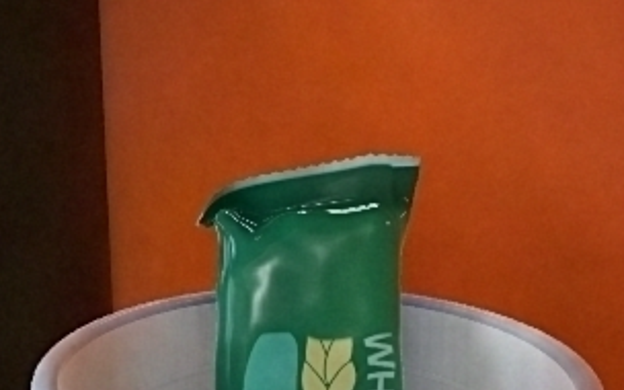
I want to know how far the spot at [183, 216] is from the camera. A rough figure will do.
~36 cm
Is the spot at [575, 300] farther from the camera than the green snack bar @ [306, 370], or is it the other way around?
the spot at [575, 300]
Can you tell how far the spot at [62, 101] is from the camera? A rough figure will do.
~43 cm
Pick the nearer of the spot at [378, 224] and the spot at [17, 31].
the spot at [378, 224]
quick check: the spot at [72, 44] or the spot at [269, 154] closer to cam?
the spot at [269, 154]
